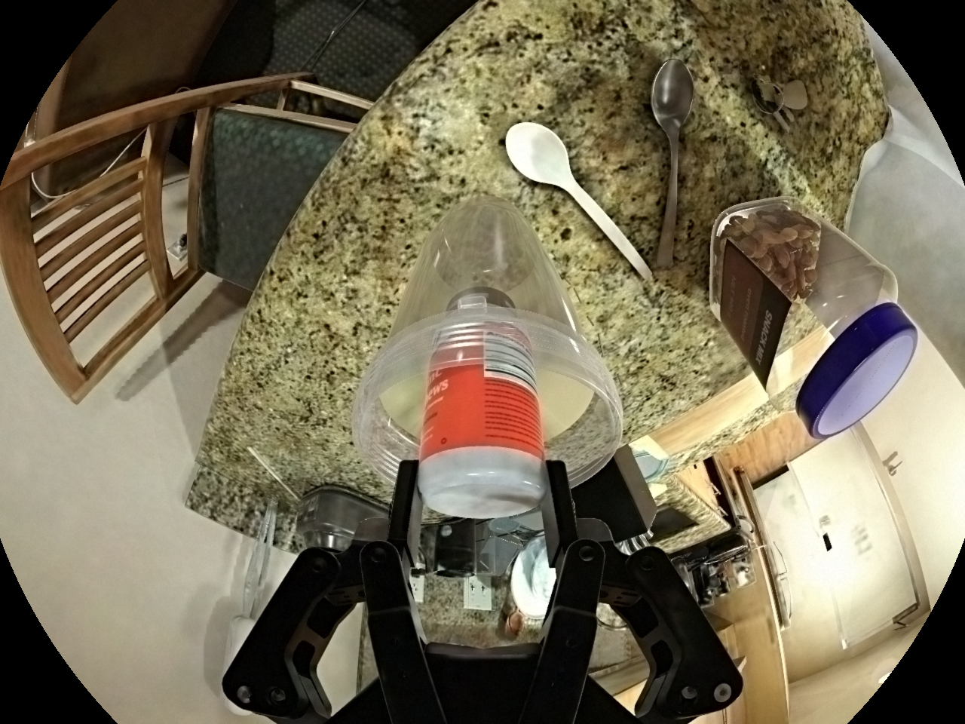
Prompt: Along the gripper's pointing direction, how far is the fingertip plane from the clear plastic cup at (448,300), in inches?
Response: Something like 0.7 in.

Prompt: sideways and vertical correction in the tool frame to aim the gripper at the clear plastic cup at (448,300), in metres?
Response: To center the clear plastic cup at (448,300) on the tool axis, the gripper moves 0.012 m left and 0.065 m up.

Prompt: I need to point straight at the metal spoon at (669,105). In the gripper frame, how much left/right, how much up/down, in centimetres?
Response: In the gripper frame, pointing the fingers straight at the metal spoon at (669,105) calls for a shift of 13.1 cm right and 17.2 cm up.

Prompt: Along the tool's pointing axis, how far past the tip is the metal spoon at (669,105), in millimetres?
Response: 149 mm ahead.

